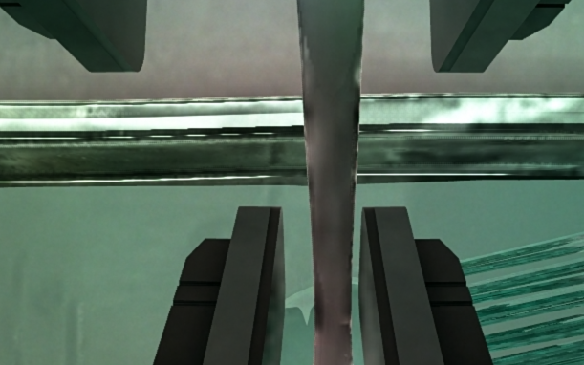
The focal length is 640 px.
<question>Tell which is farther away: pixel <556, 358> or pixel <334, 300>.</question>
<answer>pixel <556, 358></answer>
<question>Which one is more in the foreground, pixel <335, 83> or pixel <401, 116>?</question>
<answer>pixel <335, 83></answer>
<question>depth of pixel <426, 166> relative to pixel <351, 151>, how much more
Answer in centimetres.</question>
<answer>7.8 cm</answer>
